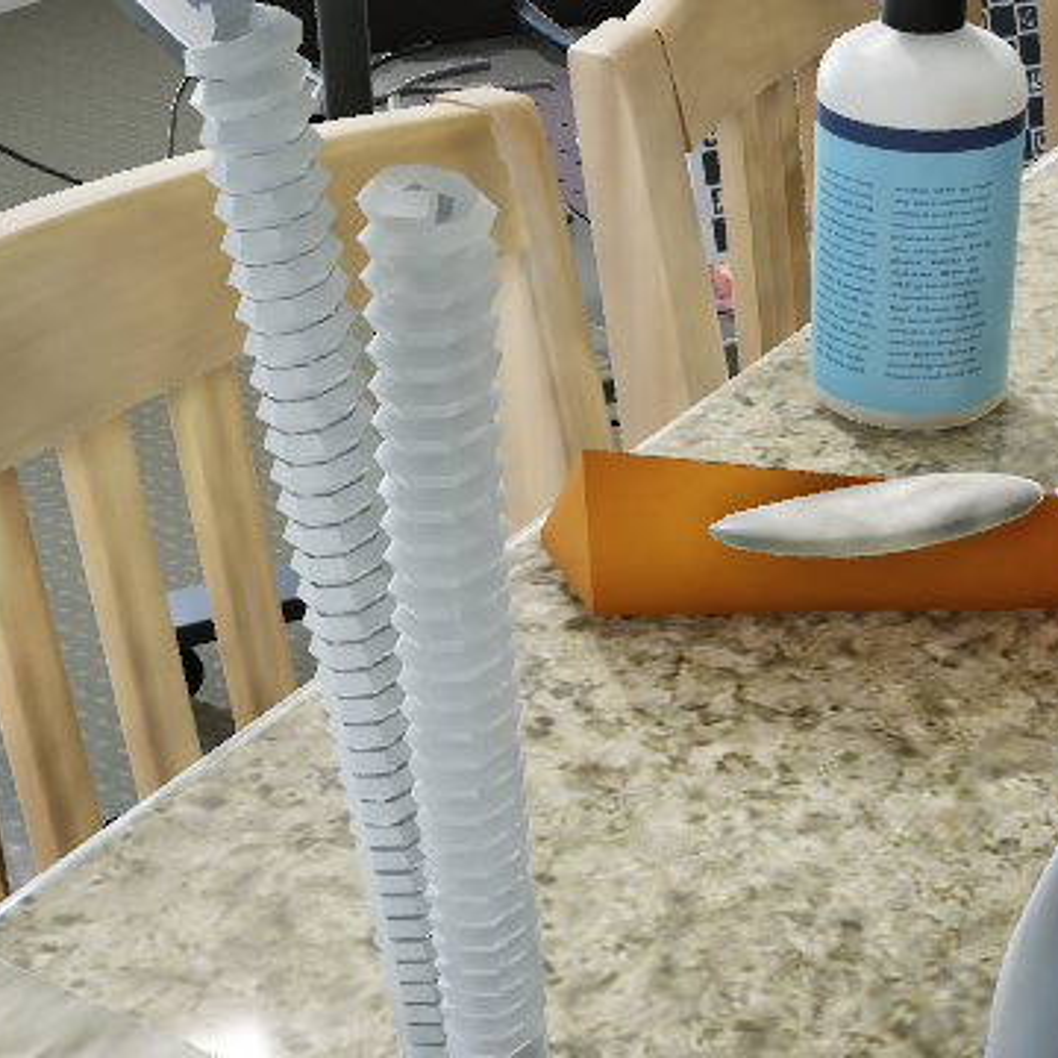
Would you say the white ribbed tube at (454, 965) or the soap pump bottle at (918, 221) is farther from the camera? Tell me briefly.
the soap pump bottle
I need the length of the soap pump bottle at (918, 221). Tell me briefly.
Roughly 0.13 metres.
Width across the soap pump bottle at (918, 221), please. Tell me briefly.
Close to 0.07 metres.
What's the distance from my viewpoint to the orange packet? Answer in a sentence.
The orange packet sits about 0.62 metres away.
